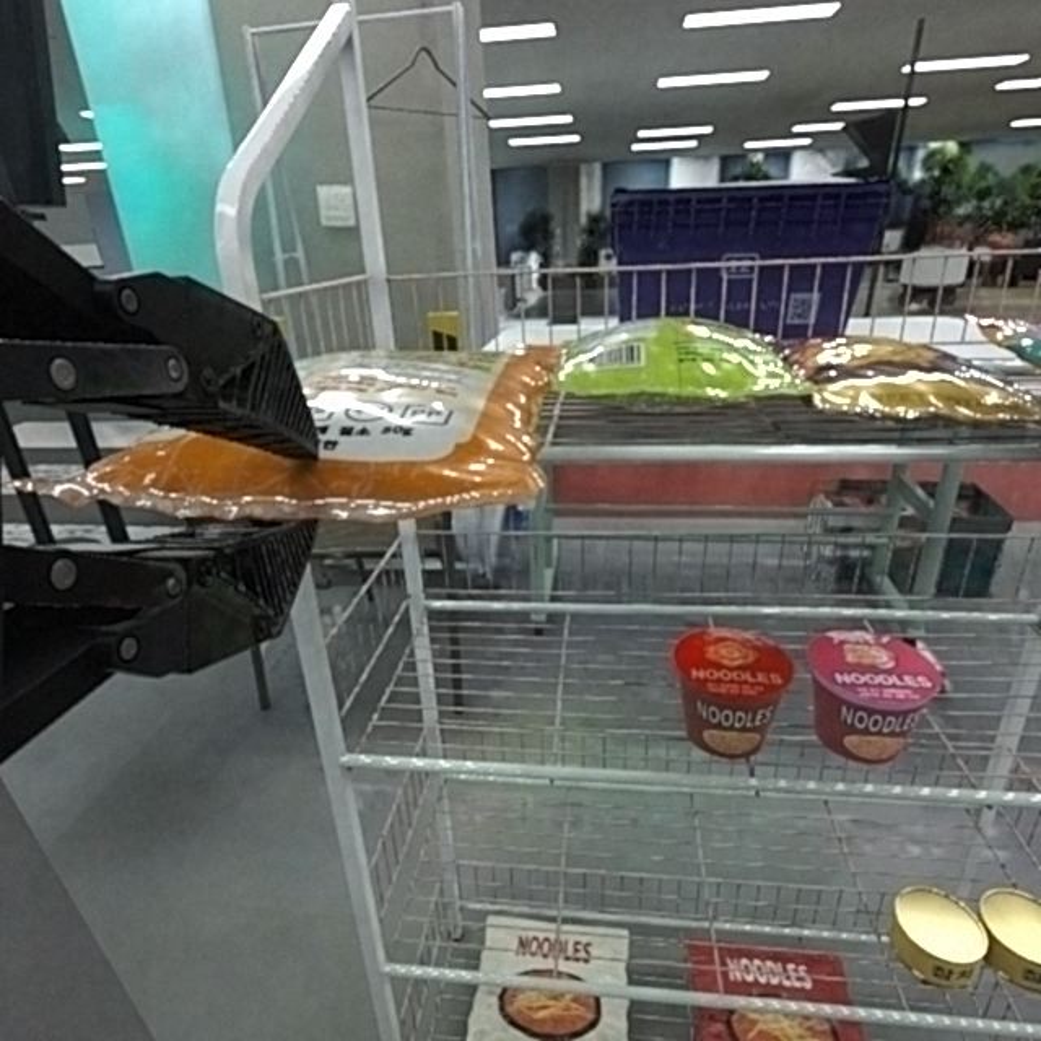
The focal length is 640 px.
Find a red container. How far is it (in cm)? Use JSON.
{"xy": [877, 711], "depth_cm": 47.4}
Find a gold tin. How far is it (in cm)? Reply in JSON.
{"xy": [926, 949], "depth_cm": 59.3}
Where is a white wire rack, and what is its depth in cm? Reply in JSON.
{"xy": [316, 669], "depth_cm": 48.6}
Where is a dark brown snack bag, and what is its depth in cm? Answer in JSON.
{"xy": [921, 399], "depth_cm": 37.5}
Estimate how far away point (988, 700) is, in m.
1.43
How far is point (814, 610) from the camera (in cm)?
69.7
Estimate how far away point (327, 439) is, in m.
0.20
